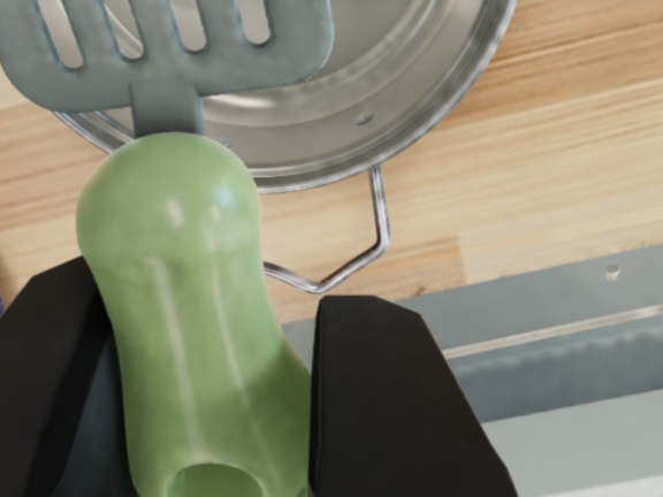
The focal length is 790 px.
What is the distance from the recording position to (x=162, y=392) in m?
0.078

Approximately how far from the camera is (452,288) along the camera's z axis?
0.694 ft

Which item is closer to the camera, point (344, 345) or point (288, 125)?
point (344, 345)

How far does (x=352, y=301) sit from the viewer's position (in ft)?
0.293

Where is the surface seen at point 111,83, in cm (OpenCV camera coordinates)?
(-2.2, -1.6, 7.8)

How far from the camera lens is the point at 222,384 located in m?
0.078

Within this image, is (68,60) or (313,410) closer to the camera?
(313,410)

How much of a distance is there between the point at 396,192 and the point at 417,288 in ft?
0.098

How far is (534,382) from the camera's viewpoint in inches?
18.59

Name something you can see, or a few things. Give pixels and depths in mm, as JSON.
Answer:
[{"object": "spatula", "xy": [184, 252], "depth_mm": 72}]

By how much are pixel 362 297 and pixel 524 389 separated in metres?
0.408

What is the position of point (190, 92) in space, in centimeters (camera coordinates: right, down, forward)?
(-1.4, -1.5, 7.8)

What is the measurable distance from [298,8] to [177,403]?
0.131 ft

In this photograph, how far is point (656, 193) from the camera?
0.196m

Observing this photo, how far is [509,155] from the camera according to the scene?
0.190m

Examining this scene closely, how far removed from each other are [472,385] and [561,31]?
1.076ft

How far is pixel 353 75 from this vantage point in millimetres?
176

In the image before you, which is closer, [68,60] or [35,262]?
[68,60]
